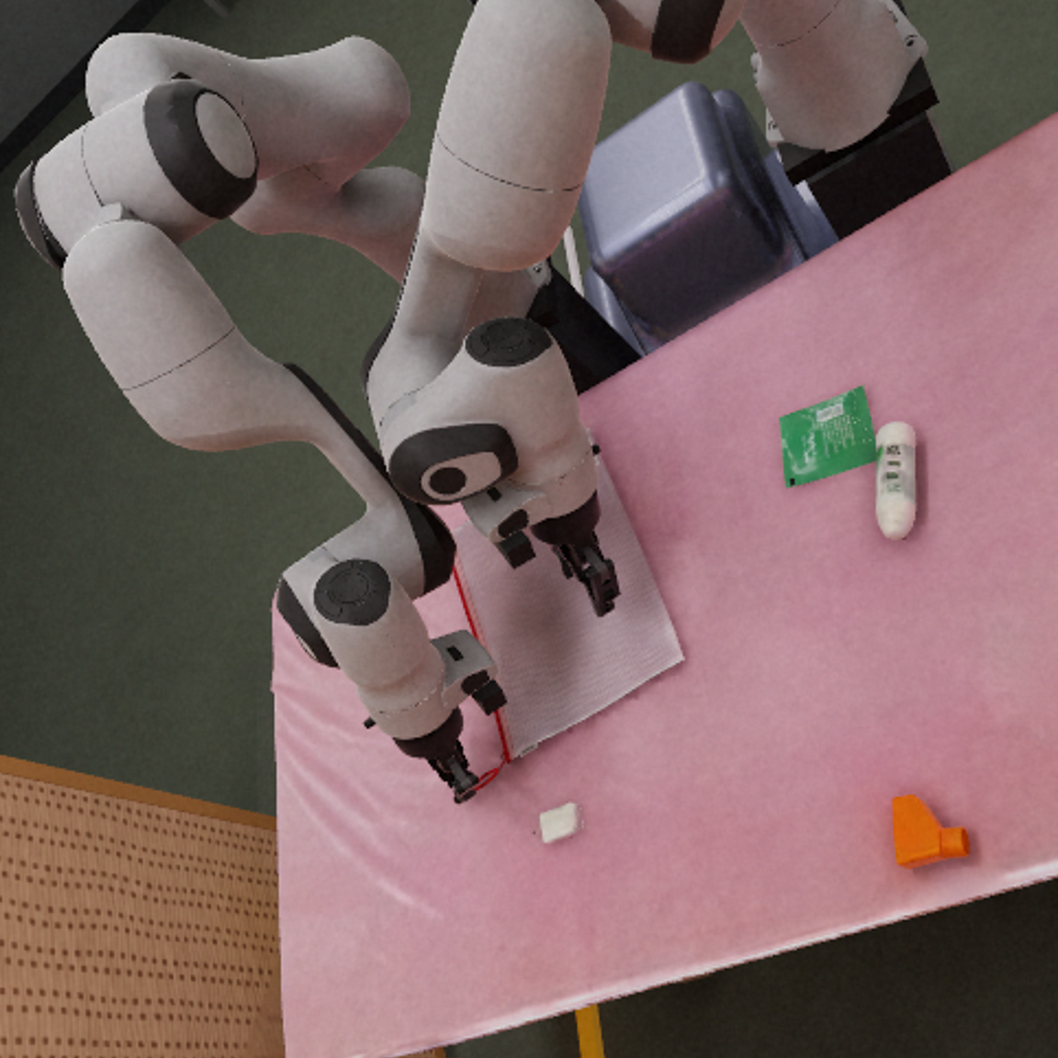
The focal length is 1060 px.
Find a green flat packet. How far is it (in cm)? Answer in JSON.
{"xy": [837, 420], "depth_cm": 107.9}
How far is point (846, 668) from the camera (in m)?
0.999
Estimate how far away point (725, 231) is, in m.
1.304
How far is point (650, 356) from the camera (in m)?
1.260
